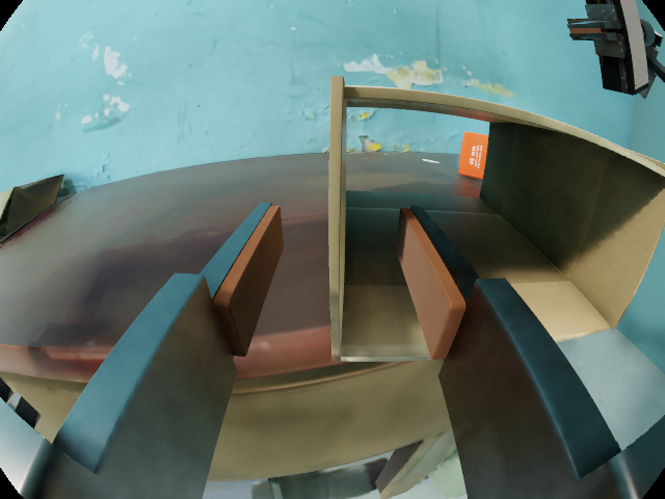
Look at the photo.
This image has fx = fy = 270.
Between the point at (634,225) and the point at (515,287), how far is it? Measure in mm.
Around 75 mm
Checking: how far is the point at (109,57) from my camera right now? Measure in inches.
Around 11.0 in
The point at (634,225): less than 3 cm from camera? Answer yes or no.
No
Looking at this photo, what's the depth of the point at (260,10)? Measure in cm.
Around 32.3 cm
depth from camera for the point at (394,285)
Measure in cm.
Around 12.6 cm
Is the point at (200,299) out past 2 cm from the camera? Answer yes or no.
Yes
